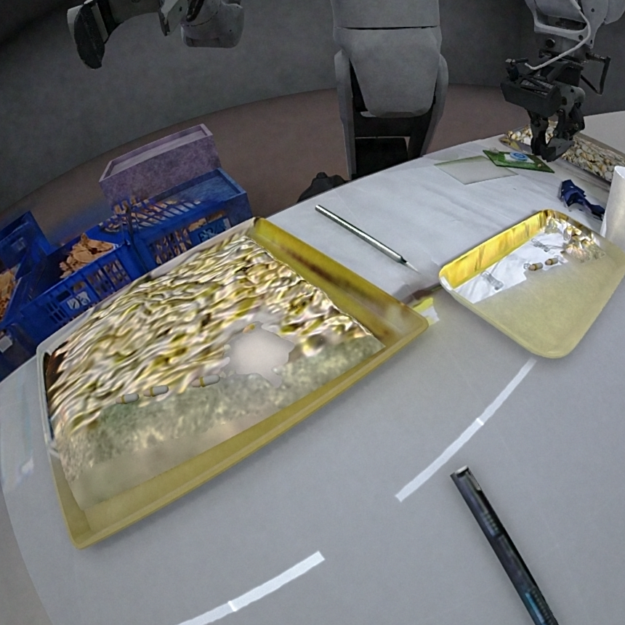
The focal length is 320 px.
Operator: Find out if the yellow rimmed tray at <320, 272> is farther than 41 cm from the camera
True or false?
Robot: false
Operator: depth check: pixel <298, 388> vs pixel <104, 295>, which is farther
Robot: pixel <104, 295>
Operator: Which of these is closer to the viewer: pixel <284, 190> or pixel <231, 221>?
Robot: pixel <231, 221>
